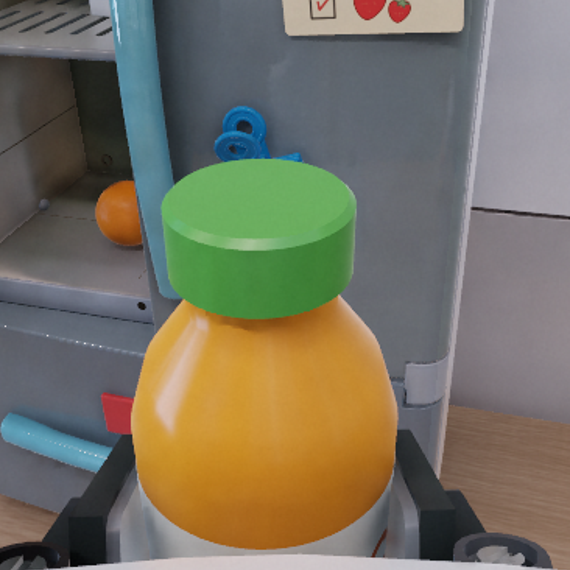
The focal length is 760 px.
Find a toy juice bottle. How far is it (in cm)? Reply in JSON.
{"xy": [271, 427], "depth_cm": 10.0}
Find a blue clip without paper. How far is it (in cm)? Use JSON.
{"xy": [256, 148], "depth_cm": 38.0}
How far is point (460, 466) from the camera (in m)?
0.678
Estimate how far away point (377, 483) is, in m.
0.112
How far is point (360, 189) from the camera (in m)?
0.405
